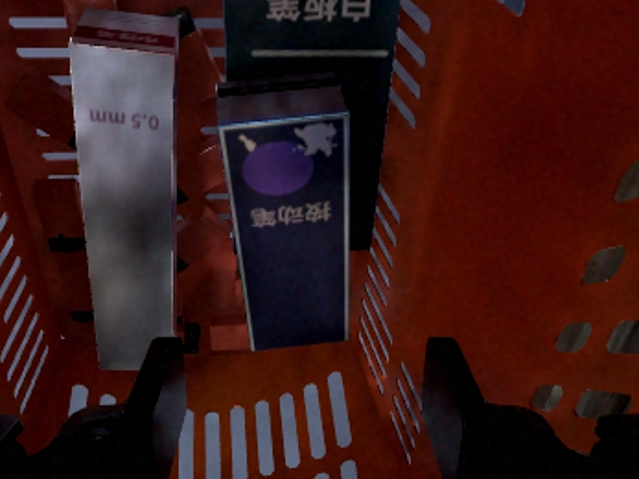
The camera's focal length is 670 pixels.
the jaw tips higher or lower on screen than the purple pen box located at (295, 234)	lower
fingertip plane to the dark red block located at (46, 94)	18 centimeters
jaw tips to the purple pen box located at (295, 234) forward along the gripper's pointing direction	13 centimeters
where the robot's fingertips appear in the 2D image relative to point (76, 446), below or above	above
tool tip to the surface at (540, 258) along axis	6 centimeters
